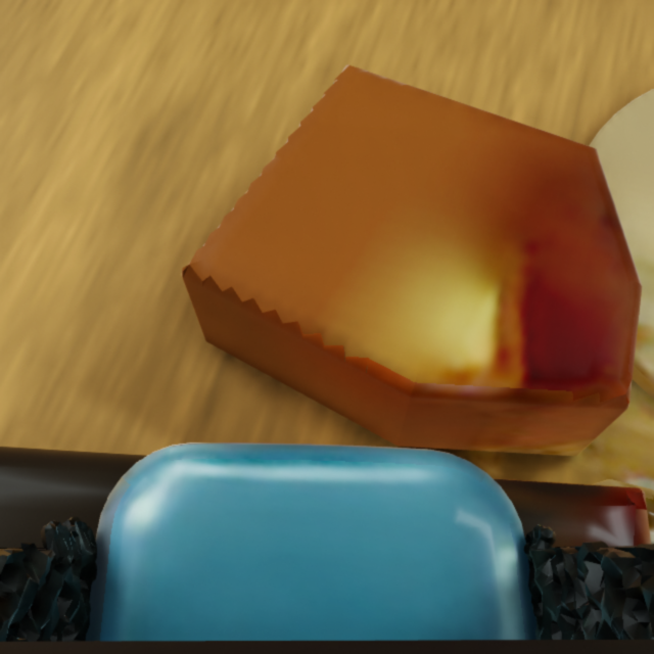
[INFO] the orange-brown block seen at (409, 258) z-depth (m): 0.184
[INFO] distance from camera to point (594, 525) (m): 0.138
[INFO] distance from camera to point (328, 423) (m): 0.213
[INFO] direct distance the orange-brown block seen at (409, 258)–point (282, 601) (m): 0.111
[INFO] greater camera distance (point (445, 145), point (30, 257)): point (30, 257)
